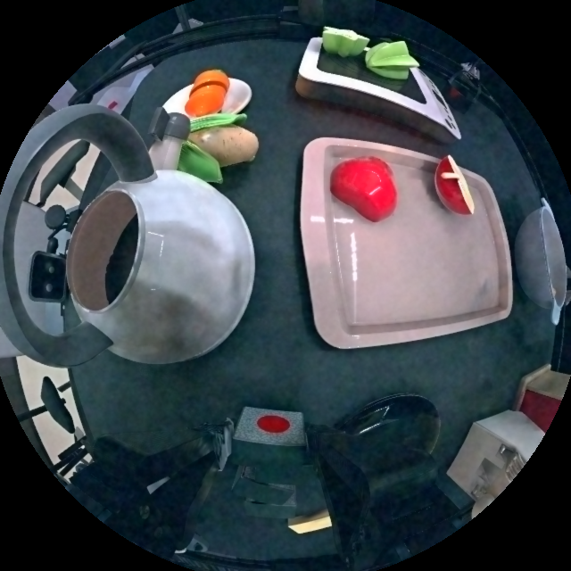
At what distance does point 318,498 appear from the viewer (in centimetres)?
11.5

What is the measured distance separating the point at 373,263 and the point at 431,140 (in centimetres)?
17.3

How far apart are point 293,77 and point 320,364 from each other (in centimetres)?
28.9

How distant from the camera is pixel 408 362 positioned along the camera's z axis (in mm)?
126

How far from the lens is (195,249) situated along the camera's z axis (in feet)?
0.24

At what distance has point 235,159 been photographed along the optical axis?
0.11m

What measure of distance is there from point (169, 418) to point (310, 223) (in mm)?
177

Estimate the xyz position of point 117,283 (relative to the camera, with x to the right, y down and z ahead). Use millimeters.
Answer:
(-133, -2, 126)

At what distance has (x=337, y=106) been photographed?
144mm

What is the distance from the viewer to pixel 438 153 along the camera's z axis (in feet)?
0.47

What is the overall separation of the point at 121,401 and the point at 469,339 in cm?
31.3

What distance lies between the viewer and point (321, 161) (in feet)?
0.40

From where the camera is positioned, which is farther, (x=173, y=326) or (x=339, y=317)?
(x=339, y=317)

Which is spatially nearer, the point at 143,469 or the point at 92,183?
the point at 143,469

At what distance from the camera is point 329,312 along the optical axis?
11.5cm

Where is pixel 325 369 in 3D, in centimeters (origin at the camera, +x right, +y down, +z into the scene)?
(2.6, 5.5, 12.6)

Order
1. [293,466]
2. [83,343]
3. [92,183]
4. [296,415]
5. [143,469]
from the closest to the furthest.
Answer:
[143,469], [83,343], [293,466], [296,415], [92,183]
